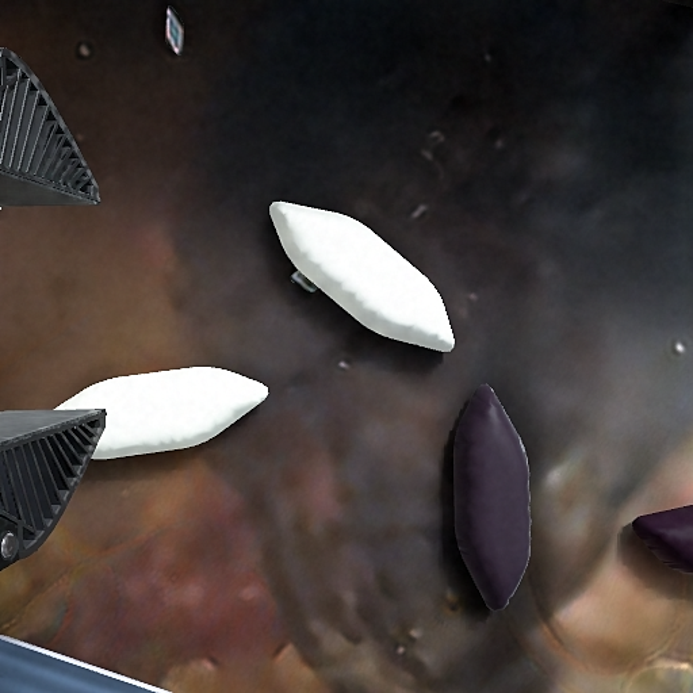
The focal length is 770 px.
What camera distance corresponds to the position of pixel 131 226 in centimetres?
25.6

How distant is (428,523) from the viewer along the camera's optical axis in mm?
266

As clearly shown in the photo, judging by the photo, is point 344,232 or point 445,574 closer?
point 344,232

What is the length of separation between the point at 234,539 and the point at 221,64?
16.0 centimetres

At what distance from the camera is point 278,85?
10.23 inches

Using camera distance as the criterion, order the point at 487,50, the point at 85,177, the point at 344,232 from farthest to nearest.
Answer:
the point at 487,50
the point at 344,232
the point at 85,177

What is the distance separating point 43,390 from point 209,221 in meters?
0.08

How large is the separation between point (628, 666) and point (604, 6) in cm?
23.3

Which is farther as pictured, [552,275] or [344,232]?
[552,275]

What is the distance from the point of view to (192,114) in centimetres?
25.8

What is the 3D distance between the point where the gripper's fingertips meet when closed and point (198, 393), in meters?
0.06

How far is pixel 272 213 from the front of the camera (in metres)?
0.25

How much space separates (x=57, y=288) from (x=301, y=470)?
0.10 m

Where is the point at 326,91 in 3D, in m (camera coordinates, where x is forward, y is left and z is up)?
(0.261, 0.007, 0.087)

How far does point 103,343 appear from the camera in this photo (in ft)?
0.84

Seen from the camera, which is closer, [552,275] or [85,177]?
[85,177]

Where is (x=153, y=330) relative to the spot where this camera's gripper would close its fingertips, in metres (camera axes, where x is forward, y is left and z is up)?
(0.062, -0.007, -0.004)

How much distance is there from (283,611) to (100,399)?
0.310 feet

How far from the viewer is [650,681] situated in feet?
0.89

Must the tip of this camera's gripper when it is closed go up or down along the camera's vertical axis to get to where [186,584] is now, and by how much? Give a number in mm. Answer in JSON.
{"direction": "down", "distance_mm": 90}

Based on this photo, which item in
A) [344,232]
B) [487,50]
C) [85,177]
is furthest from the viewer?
[487,50]

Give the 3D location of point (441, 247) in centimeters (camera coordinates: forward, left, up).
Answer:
(26.5, -3.3, 3.4)

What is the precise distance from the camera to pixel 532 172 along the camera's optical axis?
26.7cm

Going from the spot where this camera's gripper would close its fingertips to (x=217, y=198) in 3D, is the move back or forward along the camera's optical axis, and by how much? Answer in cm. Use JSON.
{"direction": "forward", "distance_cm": 6.4}

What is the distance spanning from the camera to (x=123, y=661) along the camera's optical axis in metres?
0.26

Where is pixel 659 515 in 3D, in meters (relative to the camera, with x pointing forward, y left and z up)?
(0.264, -0.108, -0.058)

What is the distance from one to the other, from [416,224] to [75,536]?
15.6 centimetres
